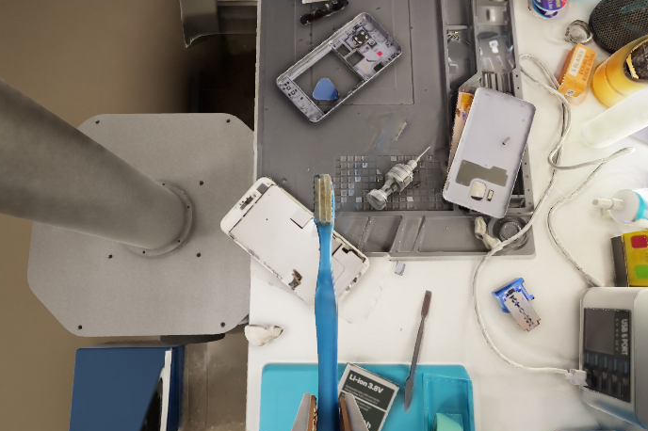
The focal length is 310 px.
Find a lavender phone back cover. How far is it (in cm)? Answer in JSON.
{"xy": [500, 115], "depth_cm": 34.8}
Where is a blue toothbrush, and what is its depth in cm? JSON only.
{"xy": [326, 317], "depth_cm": 15.9}
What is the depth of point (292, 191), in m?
0.347
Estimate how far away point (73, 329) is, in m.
0.741
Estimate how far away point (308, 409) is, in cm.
13.8
